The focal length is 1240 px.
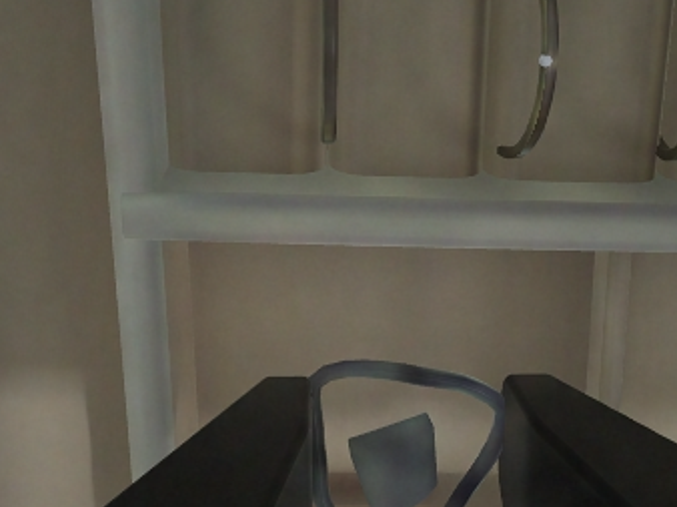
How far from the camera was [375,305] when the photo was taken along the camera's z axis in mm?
143

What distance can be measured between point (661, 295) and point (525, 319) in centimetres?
1.6

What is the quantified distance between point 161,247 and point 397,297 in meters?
0.033

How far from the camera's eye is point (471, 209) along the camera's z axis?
11.7 cm

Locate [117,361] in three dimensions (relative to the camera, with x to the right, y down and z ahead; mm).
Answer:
(-26, 13, 144)

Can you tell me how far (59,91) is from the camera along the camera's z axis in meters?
0.134

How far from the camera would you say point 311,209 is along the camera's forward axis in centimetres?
11.7

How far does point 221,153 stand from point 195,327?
0.028 metres

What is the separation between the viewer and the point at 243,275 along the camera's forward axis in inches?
5.55

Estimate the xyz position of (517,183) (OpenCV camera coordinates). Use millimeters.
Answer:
(18, -7, 123)

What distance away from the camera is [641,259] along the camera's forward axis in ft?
0.463

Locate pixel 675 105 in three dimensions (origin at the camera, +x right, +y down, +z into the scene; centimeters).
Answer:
(3.4, -1.5, 12.4)

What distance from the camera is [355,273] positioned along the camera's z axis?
0.141 m

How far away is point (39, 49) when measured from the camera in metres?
0.132

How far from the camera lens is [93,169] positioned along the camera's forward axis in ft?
0.448
